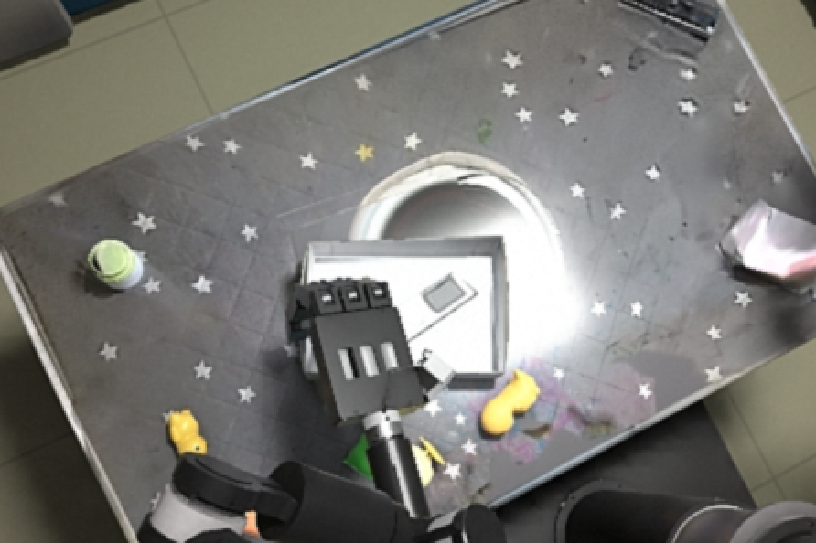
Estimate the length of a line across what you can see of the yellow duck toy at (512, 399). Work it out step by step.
Physical span: about 10.0 cm
Opposite edges: (486, 431), (532, 377)
Apparent span = sqrt((532 - 486)^2 + (431 - 377)^2) = 71 px
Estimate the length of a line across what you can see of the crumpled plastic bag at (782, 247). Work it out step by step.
Physical span: about 9.8 cm
Opposite edges: (769, 277), (797, 217)
Apparent span = sqrt((797 - 769)^2 + (277 - 217)^2) = 66 px
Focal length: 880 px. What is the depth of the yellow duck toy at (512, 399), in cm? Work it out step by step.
Depth = focal length * physical span / apparent span = 880 * 10.0 / 71 = 123.9 cm
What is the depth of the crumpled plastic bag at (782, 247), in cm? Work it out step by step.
Depth = focal length * physical span / apparent span = 880 * 9.8 / 66 = 130.7 cm
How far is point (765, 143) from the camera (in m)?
1.39
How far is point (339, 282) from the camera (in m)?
1.04
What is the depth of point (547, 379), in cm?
128.2
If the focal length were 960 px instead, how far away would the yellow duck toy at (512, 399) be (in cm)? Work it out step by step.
Depth = focal length * physical span / apparent span = 960 * 10.0 / 71 = 135.2 cm
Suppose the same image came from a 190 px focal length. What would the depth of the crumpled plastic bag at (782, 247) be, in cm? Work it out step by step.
Depth = focal length * physical span / apparent span = 190 * 9.8 / 66 = 28.2 cm
